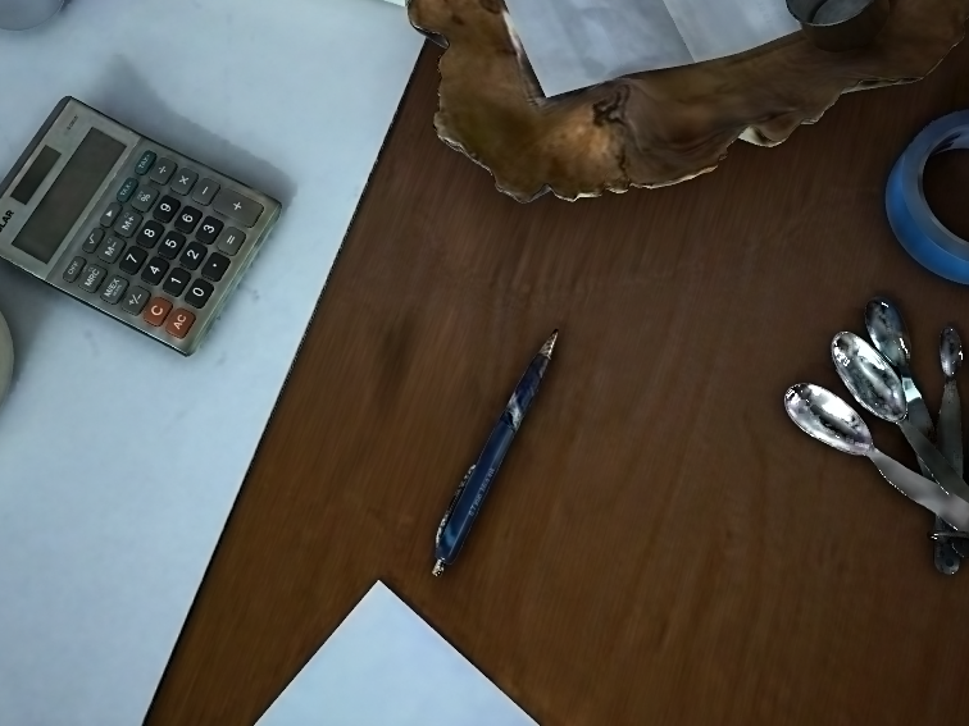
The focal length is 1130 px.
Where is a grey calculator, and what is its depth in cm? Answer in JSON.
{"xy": [149, 234], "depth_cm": 61.6}
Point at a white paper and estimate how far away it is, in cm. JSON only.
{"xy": [715, 19], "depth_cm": 65.0}
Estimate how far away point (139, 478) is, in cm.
58.6
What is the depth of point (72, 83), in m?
0.671
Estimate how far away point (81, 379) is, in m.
0.606
